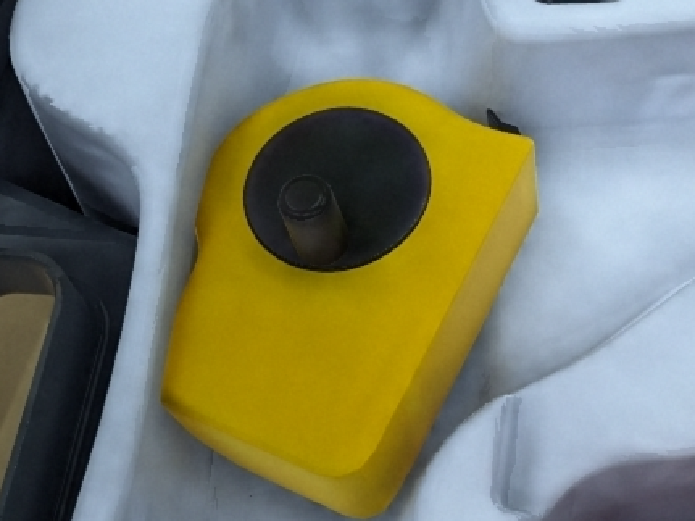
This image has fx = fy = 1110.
Not the length, the width: how wide is the yellow toy tape measure at pixel (295,360) (inches)? Reply in plain English. Looks like 1.9 inches.
depth from camera for the yellow toy tape measure at pixel (295,360)
(Unit: inches) Reply in plain English. Roughly 6.4 inches.
